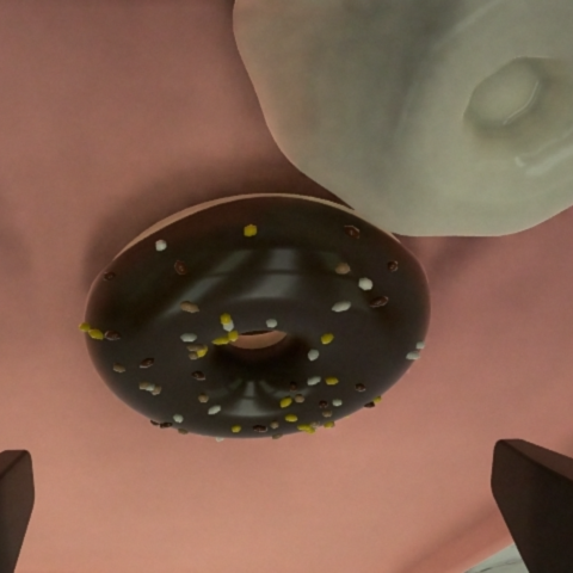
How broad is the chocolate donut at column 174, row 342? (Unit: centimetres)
Maybe 6.3 centimetres.
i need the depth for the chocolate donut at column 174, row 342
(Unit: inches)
The chocolate donut at column 174, row 342 sits about 4.2 inches away.
